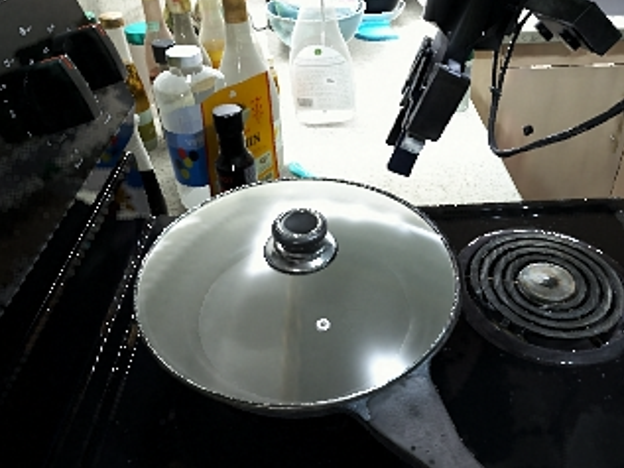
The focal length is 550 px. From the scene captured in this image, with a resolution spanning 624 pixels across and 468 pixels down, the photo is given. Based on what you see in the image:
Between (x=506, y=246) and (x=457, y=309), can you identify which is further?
(x=506, y=246)

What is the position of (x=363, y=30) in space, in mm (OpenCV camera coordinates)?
(129, -501, 1310)

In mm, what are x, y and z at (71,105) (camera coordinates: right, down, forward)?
(-172, -95, 416)

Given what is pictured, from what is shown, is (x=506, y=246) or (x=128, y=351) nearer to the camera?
(x=128, y=351)

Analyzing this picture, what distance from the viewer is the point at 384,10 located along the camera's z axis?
132.9cm

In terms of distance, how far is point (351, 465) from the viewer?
421 mm

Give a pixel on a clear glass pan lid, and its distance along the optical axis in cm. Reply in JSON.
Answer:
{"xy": [367, 293], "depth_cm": 42.7}

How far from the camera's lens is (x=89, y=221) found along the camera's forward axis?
0.513 meters

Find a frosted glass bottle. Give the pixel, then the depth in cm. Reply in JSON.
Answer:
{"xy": [243, 54], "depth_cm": 71.3}

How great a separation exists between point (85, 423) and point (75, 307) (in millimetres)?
89

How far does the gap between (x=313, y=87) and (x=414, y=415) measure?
64.6 centimetres

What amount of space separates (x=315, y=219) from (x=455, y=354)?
179mm

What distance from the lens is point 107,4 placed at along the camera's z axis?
0.894 m

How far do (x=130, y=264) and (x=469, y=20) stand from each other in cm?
41.1

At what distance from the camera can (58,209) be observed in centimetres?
41.9

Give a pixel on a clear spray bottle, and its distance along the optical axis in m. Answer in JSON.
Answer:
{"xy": [323, 54], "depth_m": 0.872}

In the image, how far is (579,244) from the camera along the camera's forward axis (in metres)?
0.571

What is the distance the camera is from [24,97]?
0.397 meters

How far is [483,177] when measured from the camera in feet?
2.578

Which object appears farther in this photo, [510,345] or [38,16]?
[510,345]
